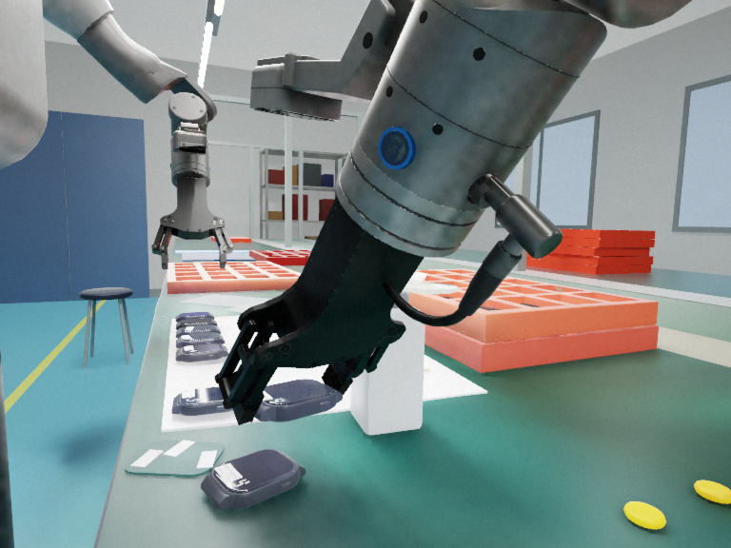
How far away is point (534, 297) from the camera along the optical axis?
617 mm

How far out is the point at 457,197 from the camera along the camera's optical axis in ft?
0.490

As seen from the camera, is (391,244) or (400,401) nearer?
(391,244)

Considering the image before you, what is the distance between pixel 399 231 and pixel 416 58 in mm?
55

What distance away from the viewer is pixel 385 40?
0.569 ft

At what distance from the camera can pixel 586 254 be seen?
1.610m

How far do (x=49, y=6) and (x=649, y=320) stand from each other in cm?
91.2

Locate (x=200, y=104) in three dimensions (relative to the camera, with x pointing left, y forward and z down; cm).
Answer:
(26.8, 72.4, -27.5)

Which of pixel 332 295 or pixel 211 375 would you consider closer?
pixel 332 295

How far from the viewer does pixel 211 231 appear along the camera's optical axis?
69.6cm

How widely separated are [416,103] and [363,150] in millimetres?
28

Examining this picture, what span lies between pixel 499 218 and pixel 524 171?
1609 mm

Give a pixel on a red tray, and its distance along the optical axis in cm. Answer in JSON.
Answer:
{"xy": [271, 276], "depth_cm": 111.3}

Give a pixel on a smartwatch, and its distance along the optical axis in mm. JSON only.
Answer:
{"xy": [277, 410], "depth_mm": 246}

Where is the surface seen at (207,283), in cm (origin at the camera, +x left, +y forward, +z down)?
(35.8, 100.8, 2.0)

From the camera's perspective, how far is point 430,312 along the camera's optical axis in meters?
0.597

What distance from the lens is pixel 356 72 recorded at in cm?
18.3

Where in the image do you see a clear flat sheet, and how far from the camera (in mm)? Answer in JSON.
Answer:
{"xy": [172, 463], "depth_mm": 292}

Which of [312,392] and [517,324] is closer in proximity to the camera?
[312,392]

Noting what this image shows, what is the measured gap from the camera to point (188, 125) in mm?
676
